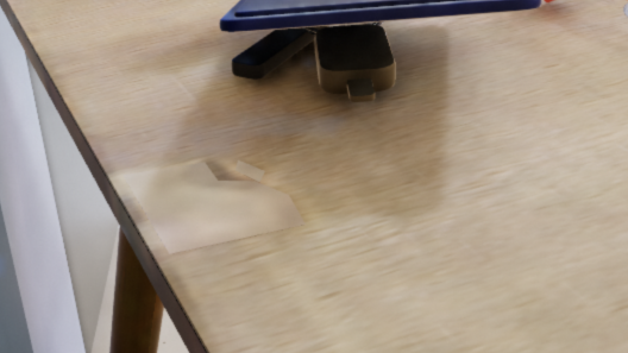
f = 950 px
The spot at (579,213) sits 21 cm from the camera.
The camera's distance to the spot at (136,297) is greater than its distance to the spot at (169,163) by 53 cm.
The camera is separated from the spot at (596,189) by 22 cm.
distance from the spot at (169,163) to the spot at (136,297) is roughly 56 cm
